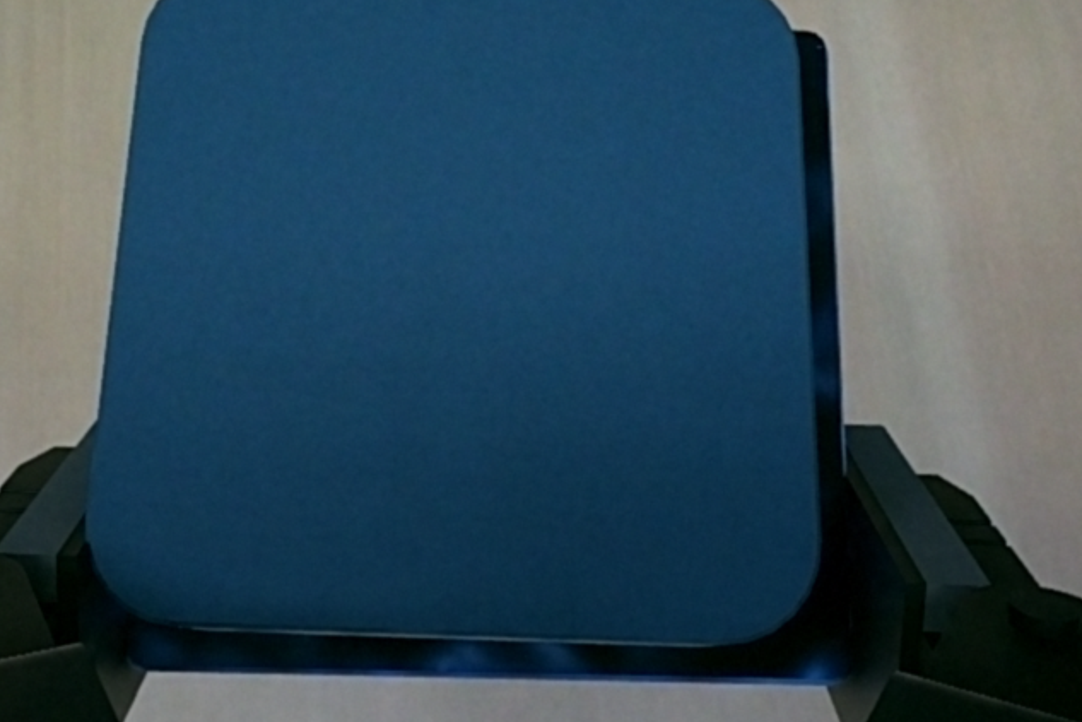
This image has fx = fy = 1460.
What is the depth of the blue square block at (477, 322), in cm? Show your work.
Physical size ~ 6.6 cm
Endpoints: (109, 314), (840, 330)
Size in pixels = sqrt((840 - 109)**2 + (330 - 314)**2) = 731 px
Depth = focal length * physical size / size in pixels = 1460 * 6.6 / 731 = 13.2 cm
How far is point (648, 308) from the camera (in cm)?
12.2
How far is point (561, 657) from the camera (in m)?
0.127
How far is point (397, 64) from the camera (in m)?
0.130
